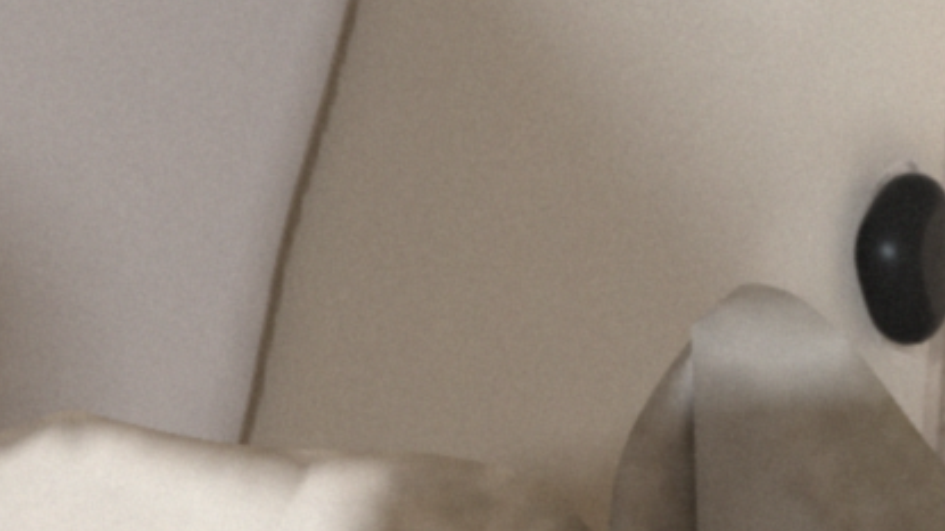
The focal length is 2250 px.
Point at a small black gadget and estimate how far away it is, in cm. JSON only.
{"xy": [911, 213], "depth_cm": 79.0}
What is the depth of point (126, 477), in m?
0.273
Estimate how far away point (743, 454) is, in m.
0.223
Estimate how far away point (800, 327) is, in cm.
22.8
